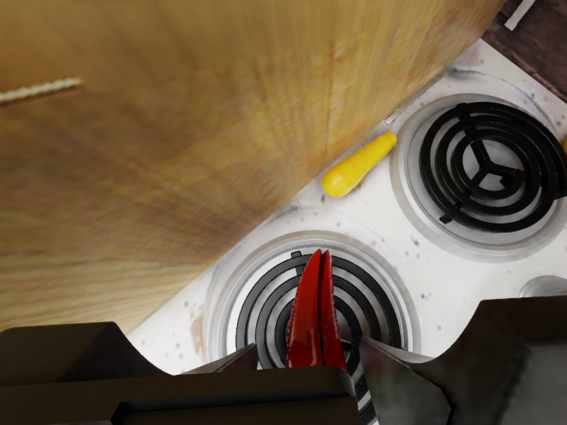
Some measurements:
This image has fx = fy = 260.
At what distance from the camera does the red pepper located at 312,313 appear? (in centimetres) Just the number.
13.7
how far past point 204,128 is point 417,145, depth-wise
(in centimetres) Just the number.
10.9
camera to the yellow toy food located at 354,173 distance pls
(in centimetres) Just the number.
17.9
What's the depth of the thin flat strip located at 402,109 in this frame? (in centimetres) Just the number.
20.6
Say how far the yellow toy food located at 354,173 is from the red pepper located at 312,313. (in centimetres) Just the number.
9.7
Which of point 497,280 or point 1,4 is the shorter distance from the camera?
point 1,4
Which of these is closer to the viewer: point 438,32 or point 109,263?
point 109,263
